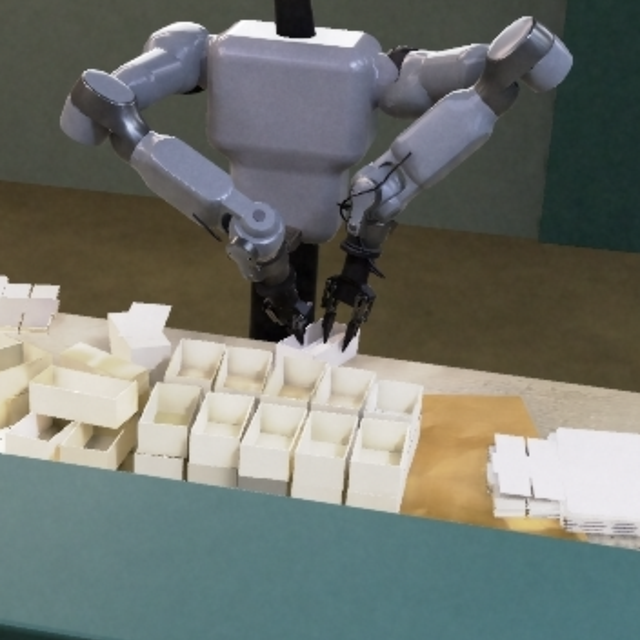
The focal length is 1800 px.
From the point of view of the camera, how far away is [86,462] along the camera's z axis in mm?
2792

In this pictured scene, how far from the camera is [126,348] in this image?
3128mm

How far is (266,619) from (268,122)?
1494 mm

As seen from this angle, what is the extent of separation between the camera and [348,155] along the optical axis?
131.30 inches

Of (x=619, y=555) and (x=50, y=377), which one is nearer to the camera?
(x=619, y=555)

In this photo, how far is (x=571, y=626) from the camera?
80.51 inches

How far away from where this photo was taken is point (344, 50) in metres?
3.288

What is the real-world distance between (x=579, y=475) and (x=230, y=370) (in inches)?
24.28

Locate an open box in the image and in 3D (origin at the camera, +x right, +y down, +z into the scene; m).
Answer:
(224, 446), at (-0.146, 0.193, 2.748)

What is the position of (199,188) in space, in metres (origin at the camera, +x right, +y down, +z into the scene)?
(-0.202, -0.220, 3.034)

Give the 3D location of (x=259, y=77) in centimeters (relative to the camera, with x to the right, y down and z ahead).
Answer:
(-11.1, -44.1, 331.1)

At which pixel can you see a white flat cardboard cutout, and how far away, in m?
[590,466], 2.916 m

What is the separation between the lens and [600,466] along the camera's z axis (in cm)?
291.8

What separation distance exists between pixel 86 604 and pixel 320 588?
0.896ft

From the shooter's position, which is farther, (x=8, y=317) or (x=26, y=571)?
(x=8, y=317)

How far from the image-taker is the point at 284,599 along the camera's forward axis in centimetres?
206.1

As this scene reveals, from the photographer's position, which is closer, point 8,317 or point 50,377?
point 50,377

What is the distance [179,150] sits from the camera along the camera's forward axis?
120.55 inches

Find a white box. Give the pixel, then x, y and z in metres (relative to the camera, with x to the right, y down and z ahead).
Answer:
(390, 471), at (0.104, 0.226, 2.684)

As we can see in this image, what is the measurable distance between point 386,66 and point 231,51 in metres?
0.283
